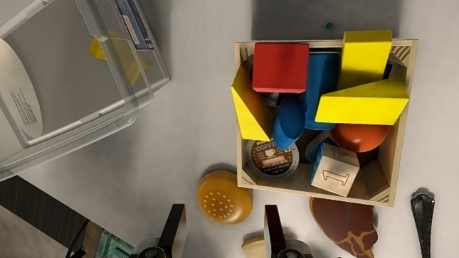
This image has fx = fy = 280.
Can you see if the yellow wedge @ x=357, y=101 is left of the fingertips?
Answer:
Nope.
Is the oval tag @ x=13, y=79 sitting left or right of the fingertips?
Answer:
Left.
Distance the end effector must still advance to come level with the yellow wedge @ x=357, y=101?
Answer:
48 millimetres.
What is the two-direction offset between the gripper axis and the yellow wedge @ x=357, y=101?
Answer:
Right: 93 millimetres; up: 60 millimetres.
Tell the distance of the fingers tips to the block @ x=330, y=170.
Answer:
104 millimetres.
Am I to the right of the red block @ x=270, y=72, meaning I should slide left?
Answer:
Nope.
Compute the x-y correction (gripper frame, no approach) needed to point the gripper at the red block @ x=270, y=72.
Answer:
Right: 31 millimetres; up: 79 millimetres.
